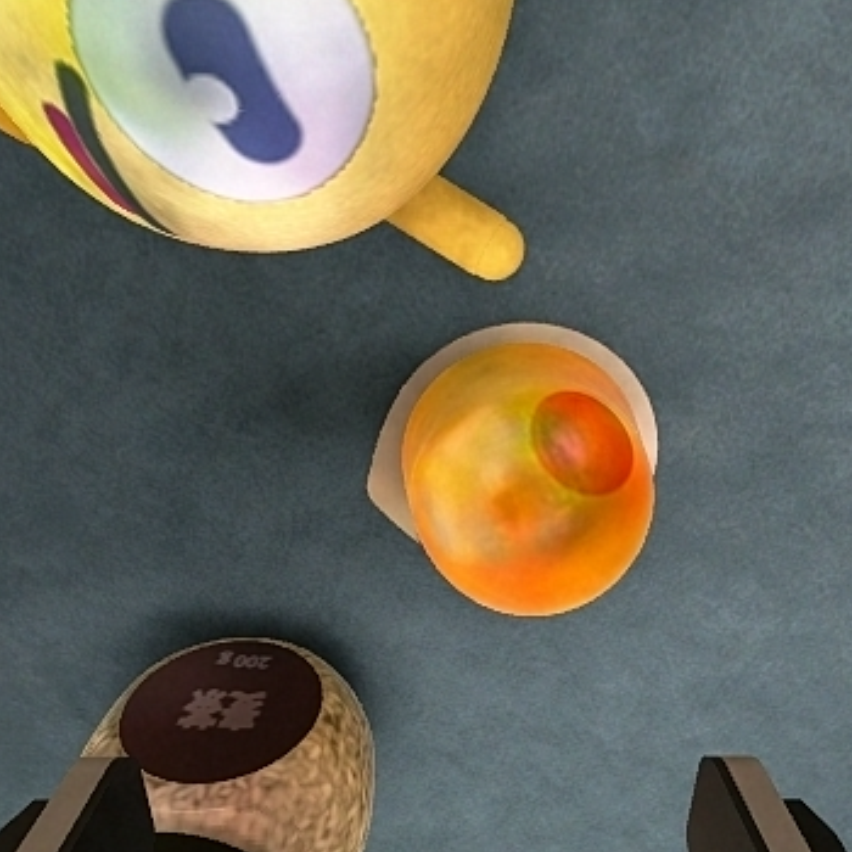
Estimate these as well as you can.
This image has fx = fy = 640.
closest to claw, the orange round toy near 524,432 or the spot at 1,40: The orange round toy near 524,432
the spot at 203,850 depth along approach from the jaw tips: 36 millimeters
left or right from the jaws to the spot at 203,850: Left
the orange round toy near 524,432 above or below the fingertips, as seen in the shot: Above
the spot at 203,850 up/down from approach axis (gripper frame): Down 68 millimeters
